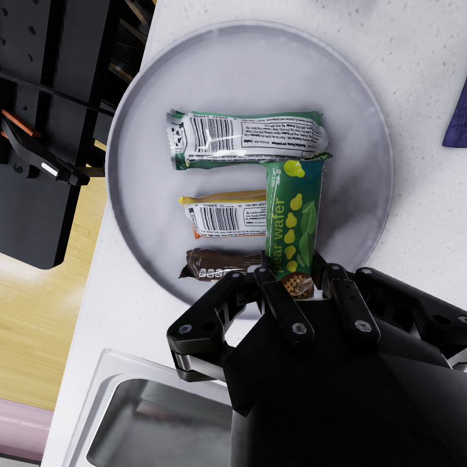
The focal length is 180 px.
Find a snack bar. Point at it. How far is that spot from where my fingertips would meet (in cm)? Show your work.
Where the fingertips would meet: at (288, 258), depth: about 17.0 cm
Snack bar: at (219, 214), depth: about 15.7 cm
Ahead = object depth - fingertip depth = 15.7 - 17.0 = -1.3 cm
Right of the fingertips: about -6.2 cm
Down from the fingertips: about -4.0 cm
Straight-line distance = sqrt(ahead^2 + right^2 + down^2) = sqrt((-1.3)^2 + (-6.2)^2 + (-4.0)^2) = 7.5 cm
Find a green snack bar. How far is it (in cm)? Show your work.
Location: (199, 146)
Edges: (167, 139), (329, 139)
Size in the image = 329 - 167 = 162 px
Real size: about 13.7 cm
Depth = focal length * real size / size in the image = 180 * 13.7 / 162 = 15.2 cm
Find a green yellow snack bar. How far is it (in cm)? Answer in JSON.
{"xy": [295, 244], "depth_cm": 14.5}
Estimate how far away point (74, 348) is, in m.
0.260
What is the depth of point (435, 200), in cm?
18.5
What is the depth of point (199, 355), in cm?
7.4
